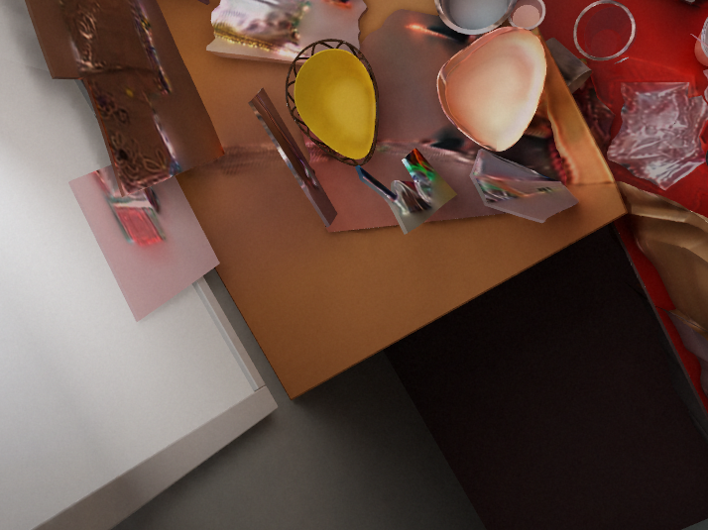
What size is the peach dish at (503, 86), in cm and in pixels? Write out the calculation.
Real size ~ 15.6 cm
Edge pixels: (463, 48), (532, 117)
Apparent size = sqrt((532 - 463)**2 + (117 - 48)**2) = 98 px
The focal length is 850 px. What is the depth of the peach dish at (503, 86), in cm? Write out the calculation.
Distance from the camera = focal length * real size / apparent size = 850 * 15.6 / 98 = 135.3 cm
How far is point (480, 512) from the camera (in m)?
2.43
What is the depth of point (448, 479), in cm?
234.4
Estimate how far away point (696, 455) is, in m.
2.25
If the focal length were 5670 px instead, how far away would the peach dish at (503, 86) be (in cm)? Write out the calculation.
Distance from the camera = focal length * real size / apparent size = 5670 * 15.6 / 98 = 902.6 cm
